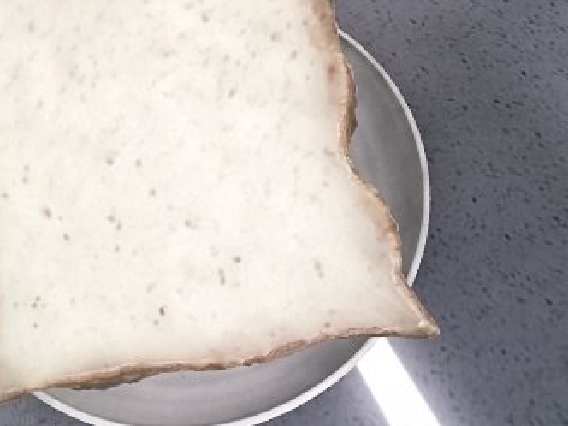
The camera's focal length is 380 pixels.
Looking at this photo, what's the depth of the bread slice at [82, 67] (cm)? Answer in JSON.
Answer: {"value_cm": 8.6}
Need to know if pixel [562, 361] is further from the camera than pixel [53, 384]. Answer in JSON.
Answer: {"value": true}
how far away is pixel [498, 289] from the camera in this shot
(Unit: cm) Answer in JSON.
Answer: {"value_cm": 17.8}
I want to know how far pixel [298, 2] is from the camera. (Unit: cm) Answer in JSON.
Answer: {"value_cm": 9.2}
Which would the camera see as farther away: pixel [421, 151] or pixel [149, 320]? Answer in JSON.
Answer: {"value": "pixel [421, 151]"}
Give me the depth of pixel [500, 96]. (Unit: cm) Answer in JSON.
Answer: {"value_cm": 21.1}
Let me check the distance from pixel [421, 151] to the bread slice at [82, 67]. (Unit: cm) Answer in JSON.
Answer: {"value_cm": 12.5}
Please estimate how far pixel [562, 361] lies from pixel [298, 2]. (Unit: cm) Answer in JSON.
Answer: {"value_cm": 15.9}
